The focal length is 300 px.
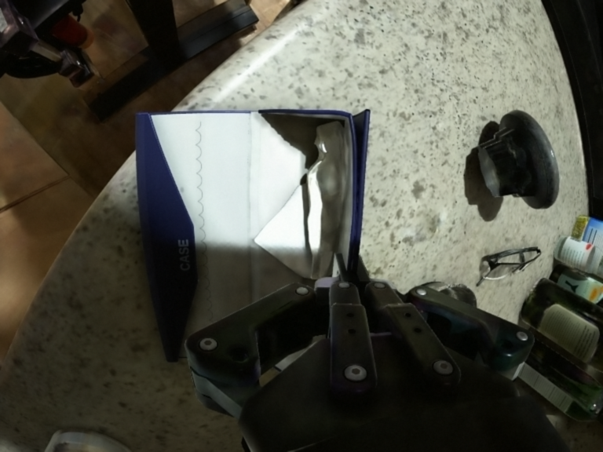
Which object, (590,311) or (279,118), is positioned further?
(590,311)

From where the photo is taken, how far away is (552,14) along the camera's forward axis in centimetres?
23.7

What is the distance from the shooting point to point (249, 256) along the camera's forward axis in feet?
0.606

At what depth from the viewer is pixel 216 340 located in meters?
0.088

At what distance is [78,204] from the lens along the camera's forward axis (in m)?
0.669

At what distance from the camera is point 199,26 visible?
0.761 m

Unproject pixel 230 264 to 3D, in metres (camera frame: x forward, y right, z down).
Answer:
(0.183, -0.044, 0.023)

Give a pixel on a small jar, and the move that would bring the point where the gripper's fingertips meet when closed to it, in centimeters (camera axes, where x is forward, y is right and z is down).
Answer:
(569,247), offset (18.3, 41.0, 1.0)

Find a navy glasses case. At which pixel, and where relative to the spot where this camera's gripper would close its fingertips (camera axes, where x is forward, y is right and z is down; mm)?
[198,274], offset (6, -89, 5)

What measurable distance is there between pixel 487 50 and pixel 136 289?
367 mm

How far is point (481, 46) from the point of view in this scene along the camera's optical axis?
0.719 ft

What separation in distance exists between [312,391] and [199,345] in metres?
0.037

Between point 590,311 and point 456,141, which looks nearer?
point 456,141

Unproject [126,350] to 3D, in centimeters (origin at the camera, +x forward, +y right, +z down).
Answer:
(19.3, -13.4, 9.5)

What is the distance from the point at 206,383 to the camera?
3.28 inches

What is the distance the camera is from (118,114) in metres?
0.833

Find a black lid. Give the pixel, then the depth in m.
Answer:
(528,147), 0.194 m

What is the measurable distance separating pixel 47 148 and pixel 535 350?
139.2 cm

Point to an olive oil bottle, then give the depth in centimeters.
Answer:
[554,312], 32.9 centimeters

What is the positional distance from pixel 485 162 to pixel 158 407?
0.368m
